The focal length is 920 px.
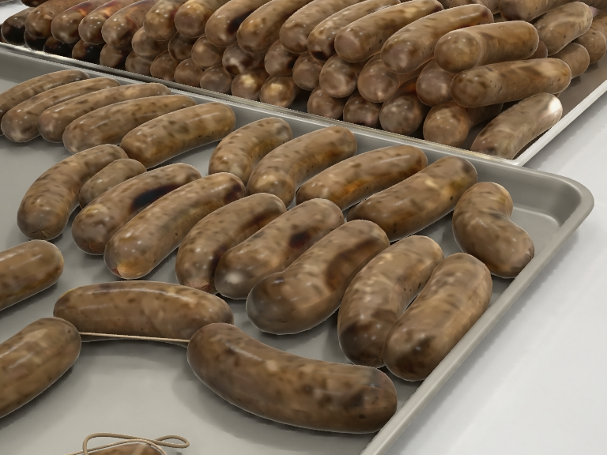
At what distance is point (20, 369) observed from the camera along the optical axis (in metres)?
0.455

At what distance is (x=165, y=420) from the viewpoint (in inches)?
17.90

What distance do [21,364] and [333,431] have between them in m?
0.160

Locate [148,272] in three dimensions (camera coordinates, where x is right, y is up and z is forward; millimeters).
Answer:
(-95, -28, 565)

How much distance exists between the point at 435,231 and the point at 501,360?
133 mm

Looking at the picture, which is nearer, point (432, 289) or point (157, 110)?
point (432, 289)

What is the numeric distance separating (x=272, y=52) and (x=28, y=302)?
32.1cm

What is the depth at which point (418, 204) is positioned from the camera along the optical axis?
57.3 cm

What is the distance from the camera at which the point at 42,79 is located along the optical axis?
31.67 inches

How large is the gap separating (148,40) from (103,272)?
327 mm

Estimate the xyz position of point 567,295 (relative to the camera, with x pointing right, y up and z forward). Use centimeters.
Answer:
(15.1, -3.9, 52.6)

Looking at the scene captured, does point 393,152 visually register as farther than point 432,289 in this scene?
Yes

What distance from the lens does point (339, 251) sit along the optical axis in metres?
0.520

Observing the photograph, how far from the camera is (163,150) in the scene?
69.1 centimetres

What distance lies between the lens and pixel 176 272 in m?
0.536

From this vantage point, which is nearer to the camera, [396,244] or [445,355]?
[445,355]

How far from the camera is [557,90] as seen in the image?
0.717 meters

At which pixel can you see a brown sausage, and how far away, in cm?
[23,268], 54.0 cm
